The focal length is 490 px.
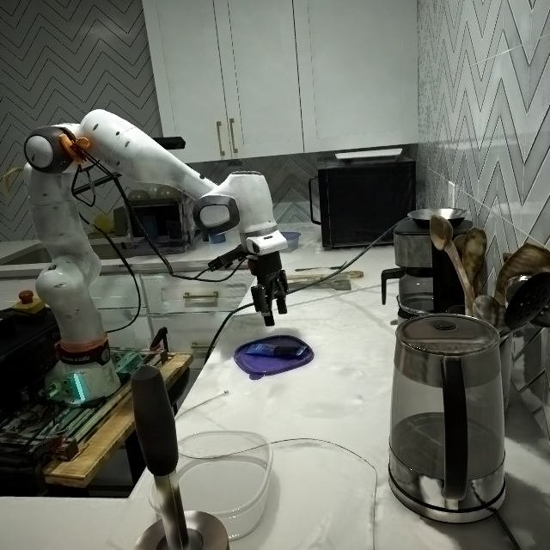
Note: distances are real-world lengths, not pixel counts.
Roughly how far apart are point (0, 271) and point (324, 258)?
4.767 feet

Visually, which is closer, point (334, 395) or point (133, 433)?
point (334, 395)

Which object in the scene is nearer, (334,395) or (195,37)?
(334,395)

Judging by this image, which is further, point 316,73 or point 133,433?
point 316,73

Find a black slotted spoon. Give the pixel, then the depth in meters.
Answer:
[540,278], 0.613 meters

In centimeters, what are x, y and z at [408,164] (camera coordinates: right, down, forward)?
(50.1, -41.4, 184.2)

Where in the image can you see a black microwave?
(353, 188)

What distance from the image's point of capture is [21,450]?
1.107 m

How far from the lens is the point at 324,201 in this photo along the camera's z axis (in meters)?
1.908

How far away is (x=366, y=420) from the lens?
0.865 metres

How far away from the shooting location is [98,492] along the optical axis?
2.083 meters

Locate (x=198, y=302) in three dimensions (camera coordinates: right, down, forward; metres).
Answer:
(-0.328, 0.120, 2.120)

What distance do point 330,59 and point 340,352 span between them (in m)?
1.399

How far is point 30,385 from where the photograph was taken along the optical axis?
132.8 cm

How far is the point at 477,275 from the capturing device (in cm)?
97.5

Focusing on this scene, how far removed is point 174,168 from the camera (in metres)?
1.168

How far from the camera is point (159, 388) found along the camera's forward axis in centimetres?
36.5

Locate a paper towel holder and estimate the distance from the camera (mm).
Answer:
(165,459), 377 mm

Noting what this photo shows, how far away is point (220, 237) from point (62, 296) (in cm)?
117.6

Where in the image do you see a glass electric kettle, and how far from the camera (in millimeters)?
[441, 421], 600 millimeters

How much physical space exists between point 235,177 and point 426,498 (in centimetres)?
71.6
